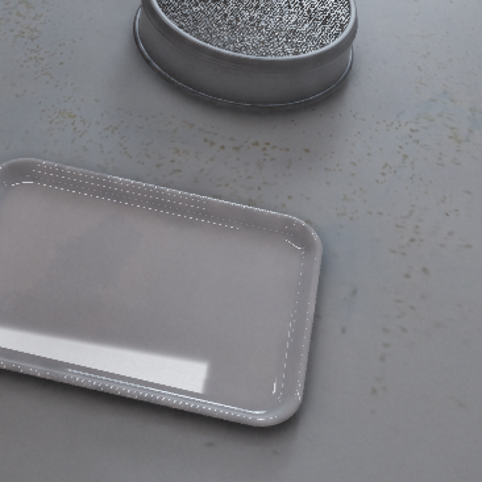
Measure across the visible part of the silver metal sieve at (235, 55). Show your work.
Real size ≈ 18.9 cm
Edge pixels: (141, 55), (352, 55)
Apparent size = 352 − 141 = 211 px
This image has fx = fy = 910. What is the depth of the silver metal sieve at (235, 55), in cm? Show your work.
Depth = focal length × real size ÷ apparent size = 910 × 18.9 ÷ 211 = 81.5 cm
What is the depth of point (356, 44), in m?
0.88
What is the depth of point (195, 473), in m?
0.58
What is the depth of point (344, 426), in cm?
61.2
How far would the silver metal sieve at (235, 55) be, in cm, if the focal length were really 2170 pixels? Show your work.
Depth = focal length × real size ÷ apparent size = 2170 × 18.9 ÷ 211 = 194.4 cm
